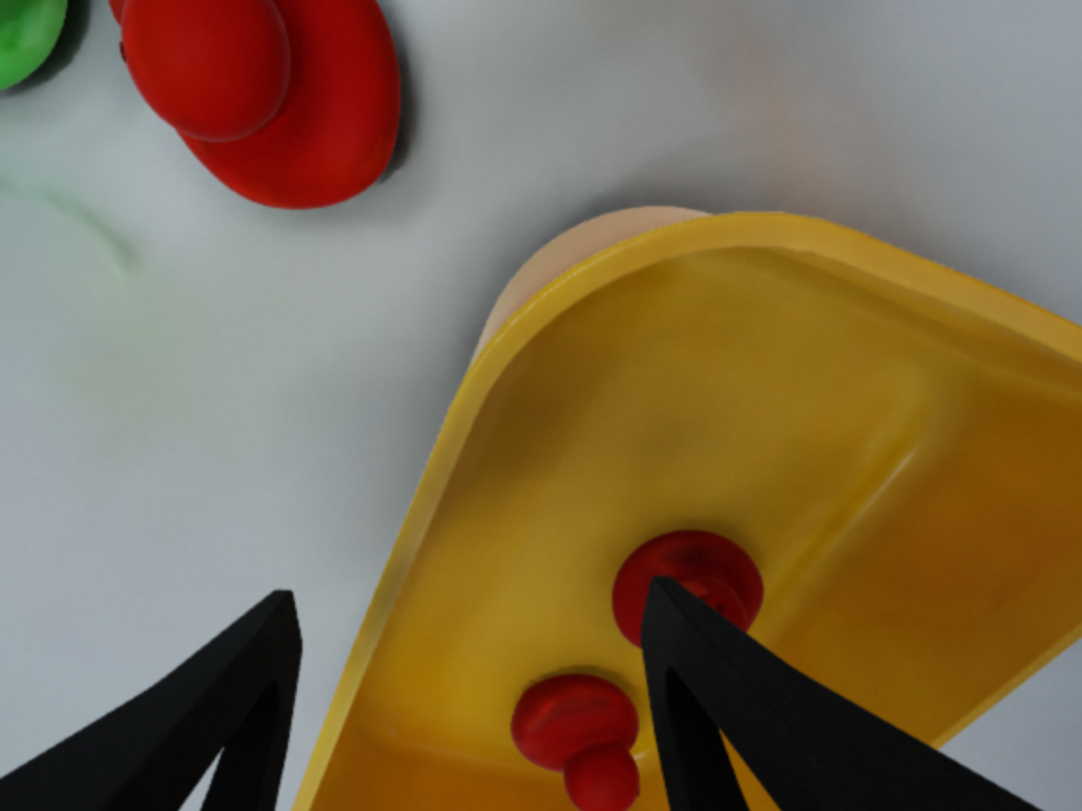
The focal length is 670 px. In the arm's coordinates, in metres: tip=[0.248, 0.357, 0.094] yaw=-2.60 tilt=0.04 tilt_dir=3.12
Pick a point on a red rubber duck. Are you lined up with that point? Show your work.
Red rubber duck: at (587, 715)
Spot straight below the gripper: (461, 406)
Gap right in the picture ~ 0.045 m
Gap up in the picture ~ -0.121 m
Picture right, in the arm's axes = (cos(yaw), sin(yaw)) = (cos(-2.60), sin(-2.60)) = (-0.857, -0.516)
Picture up, in the arm's axes = (-sin(yaw), cos(yaw)) = (0.516, -0.857)
Move = gap right * picture right + gap up * picture up = 0.045 * (-0.857, -0.516) + (-0.121) * (0.516, -0.857) = (-0.101, 0.080) m
New position = tip + move = (0.248, 0.357) + (-0.101, 0.080) = (0.147, 0.437) m
Distance to move = sqrt((-0.101)**2 + 0.080**2) = 0.129 m
Lined up (within 0.02 m)? 0.129 >= 0.02, so no
